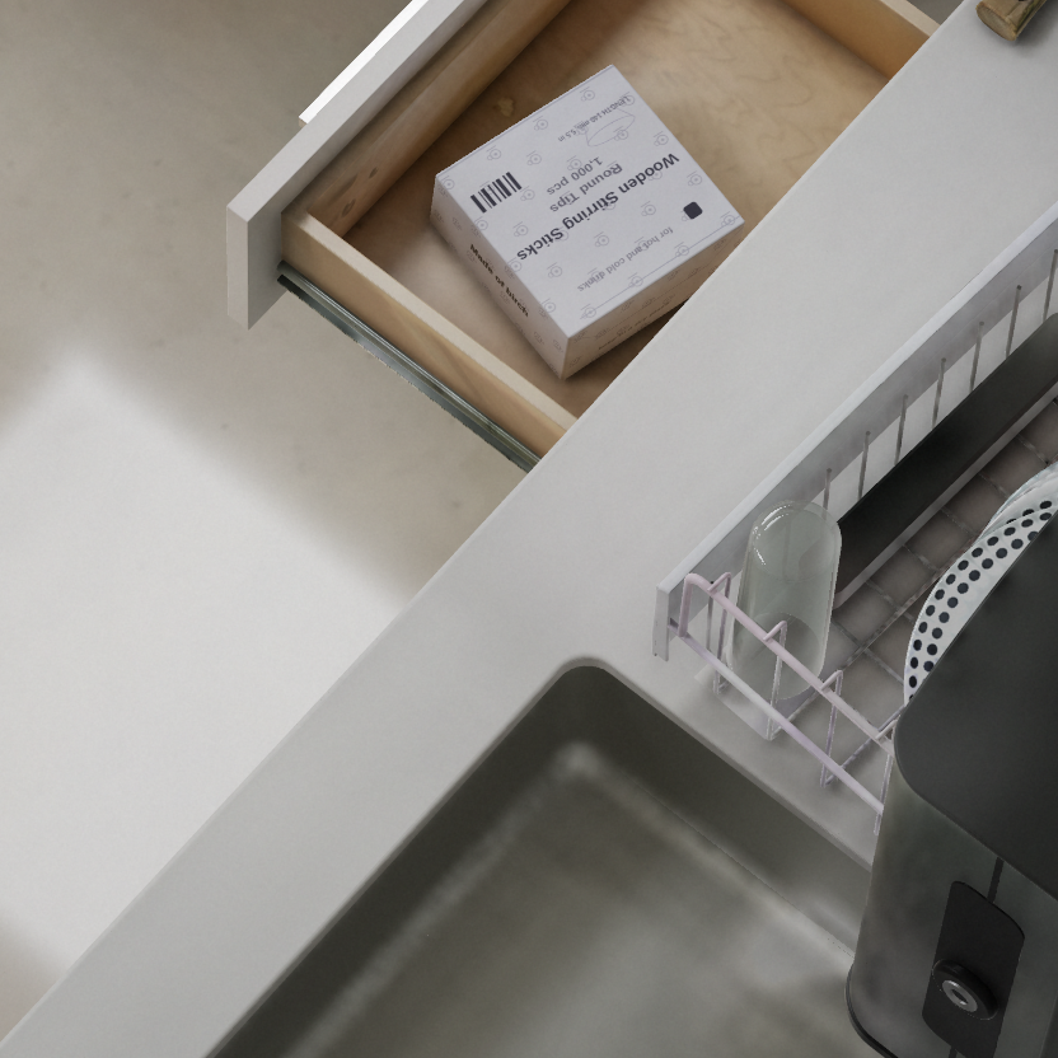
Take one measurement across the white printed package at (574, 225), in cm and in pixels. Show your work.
Actual size ≈ 16.0 cm
Edges: (490, 295), (678, 141)
Apparent size = √((678 - 490)² + (295 - 141)²) = 243 px
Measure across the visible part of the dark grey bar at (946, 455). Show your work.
Actual size ≈ 4.0 cm
Edges: (926, 434), (970, 479)
Apparent size = √((970 - 926)² + (479 - 434)²) = 63 px
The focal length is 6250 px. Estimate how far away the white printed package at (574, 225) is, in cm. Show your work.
Distance = focal length × actual size / apparent size = 6250 × 16.0 / 243 = 411.5 cm
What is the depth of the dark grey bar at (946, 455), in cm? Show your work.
Distance = focal length × actual size / apparent size = 6250 × 4.0 / 63 = 396.8 cm
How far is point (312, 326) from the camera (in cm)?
490.3
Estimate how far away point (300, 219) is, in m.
4.056
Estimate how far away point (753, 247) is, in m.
3.986
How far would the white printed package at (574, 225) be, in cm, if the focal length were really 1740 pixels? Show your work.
Distance = focal length × actual size / apparent size = 1740 × 16.0 / 243 = 114.6 cm
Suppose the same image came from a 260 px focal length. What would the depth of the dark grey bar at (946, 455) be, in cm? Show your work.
Distance = focal length × actual size / apparent size = 260 × 4.0 / 63 = 16.5 cm
